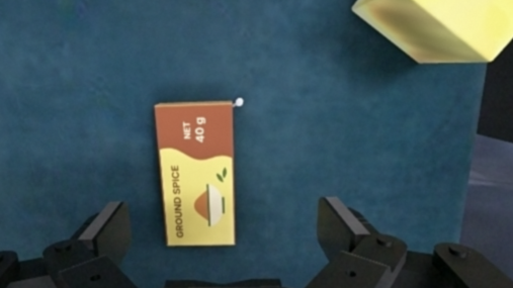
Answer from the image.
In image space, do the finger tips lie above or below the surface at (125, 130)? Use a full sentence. In the photo, the finger tips are below the surface at (125, 130).
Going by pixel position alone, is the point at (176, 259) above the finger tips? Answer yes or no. No.
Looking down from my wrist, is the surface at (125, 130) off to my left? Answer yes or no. Yes
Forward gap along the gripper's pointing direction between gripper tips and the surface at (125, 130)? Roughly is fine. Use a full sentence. The fingertips would draw even with the surface at (125, 130) after a forward move of 0.13m.
